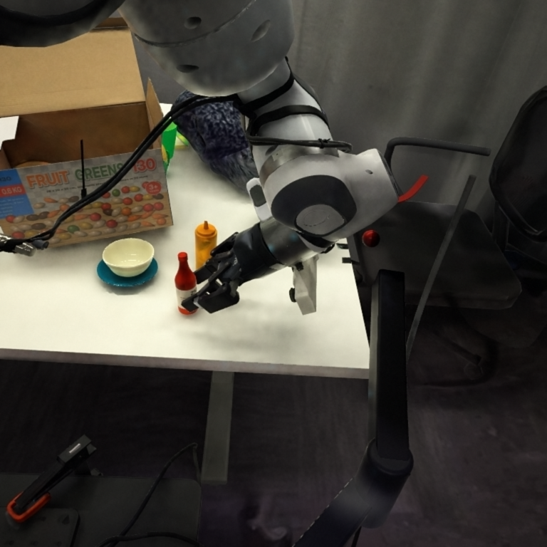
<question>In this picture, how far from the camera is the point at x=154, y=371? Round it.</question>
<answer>Approximately 61 inches</answer>
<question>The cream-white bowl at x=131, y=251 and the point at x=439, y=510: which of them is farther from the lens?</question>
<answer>The point at x=439, y=510</answer>
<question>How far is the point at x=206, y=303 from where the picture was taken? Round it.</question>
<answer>Approximately 25 inches</answer>
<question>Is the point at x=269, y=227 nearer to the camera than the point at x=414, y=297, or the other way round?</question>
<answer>The point at x=269, y=227</answer>
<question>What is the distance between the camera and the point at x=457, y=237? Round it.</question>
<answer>Approximately 59 inches</answer>
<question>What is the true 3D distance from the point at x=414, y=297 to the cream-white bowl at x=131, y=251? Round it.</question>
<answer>Approximately 32 inches</answer>
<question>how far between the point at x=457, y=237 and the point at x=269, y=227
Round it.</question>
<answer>Approximately 43 inches</answer>
